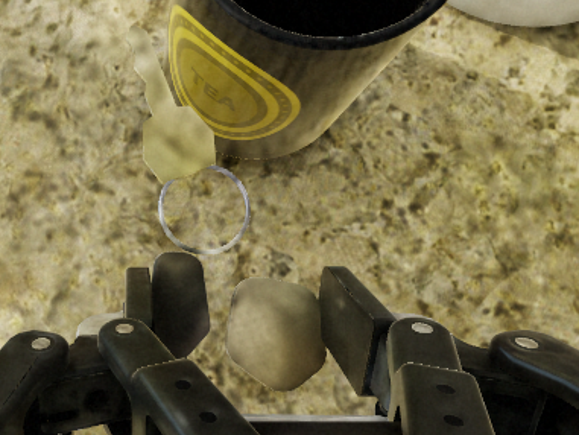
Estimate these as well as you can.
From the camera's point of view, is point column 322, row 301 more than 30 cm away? nope
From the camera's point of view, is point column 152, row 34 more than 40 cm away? nope
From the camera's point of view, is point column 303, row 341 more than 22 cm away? nope
